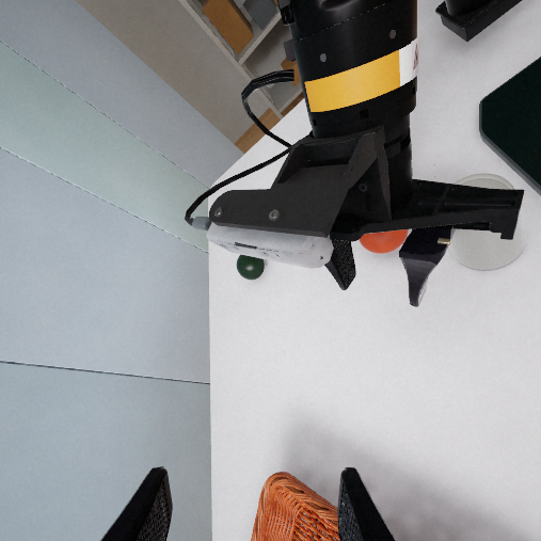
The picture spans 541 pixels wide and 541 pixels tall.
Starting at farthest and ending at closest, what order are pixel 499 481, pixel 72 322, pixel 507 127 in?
pixel 72 322
pixel 507 127
pixel 499 481

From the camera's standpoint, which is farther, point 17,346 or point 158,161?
point 158,161

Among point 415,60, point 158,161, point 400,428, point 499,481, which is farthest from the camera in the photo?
point 158,161

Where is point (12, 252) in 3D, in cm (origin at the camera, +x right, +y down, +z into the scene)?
(-46.7, -3.2, 49.6)

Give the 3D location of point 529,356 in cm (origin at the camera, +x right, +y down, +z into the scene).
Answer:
(24.3, 8.1, 25.8)

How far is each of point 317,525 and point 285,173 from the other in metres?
0.382

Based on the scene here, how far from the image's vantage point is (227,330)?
554 mm

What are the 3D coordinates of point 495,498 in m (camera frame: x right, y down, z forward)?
(0.196, 0.199, 0.240)

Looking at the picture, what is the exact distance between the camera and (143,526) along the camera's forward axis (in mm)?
74

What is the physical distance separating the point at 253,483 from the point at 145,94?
1261 mm

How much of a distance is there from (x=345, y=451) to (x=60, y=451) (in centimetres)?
43.0

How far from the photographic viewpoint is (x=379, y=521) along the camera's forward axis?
7.3 centimetres

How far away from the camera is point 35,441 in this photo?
41.0cm

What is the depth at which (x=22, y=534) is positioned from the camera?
0.353m

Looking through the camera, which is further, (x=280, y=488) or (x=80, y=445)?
(x=80, y=445)

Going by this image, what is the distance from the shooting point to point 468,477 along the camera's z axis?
0.837 feet

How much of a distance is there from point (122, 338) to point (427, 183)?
2.022ft

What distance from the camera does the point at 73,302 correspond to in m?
0.540

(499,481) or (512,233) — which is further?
(499,481)

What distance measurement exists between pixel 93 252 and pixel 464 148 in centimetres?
70.7

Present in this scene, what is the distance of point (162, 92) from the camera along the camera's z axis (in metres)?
1.129

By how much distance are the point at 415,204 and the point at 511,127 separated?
0.288 meters

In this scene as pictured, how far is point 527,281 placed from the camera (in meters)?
0.279
